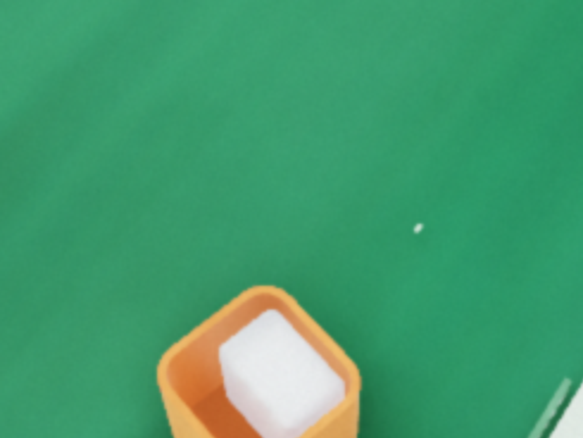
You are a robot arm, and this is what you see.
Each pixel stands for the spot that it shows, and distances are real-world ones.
Straight-line distance, the point at <184, 358> to the point at <136, 167>?
roughly 74mm

The small orange box at <289, 382> or the point at <120, 351>: which one is farther away from the camera?
the point at <120, 351>

Looking at this photo, what's the depth of the point at <312, 158>?
roughly 317mm

How far off is the point at <441, 146> from whoever took this picture?
roughly 318mm

Camera-to-point at <327, 351> range?
roughly 255mm

What distance separates the point at <512, 396> from the camera?
roughly 283mm

From where this photo was taken, how far away is the point at <184, 358>?
roughly 258mm

What's the z-distance of the point at <136, 167> from the camera?
roughly 317mm

